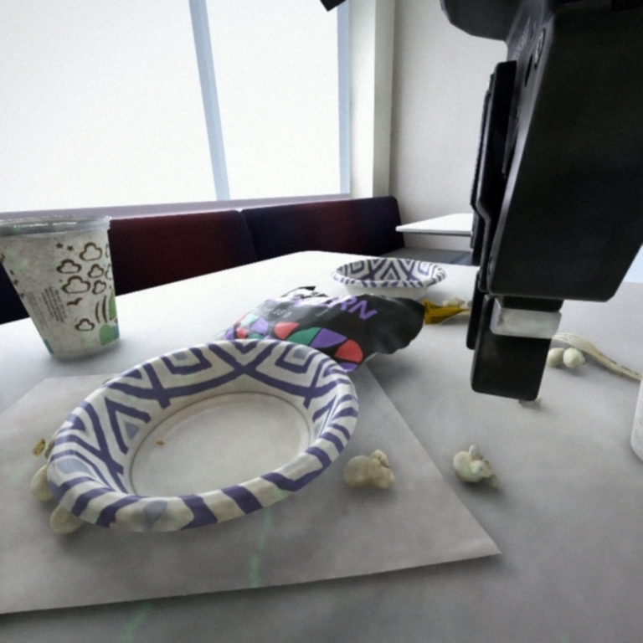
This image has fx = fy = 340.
Prompt: Camera distance of the spot at pixel 368,246?
Response: Estimated at 1.993 m.

Prompt: what depth is the paper cup @ 74,263 at
Response: Its depth is about 0.284 m.

Prompt: please estimate depth for the yellow wrapper @ 440,313
Response: Approximately 0.365 m.

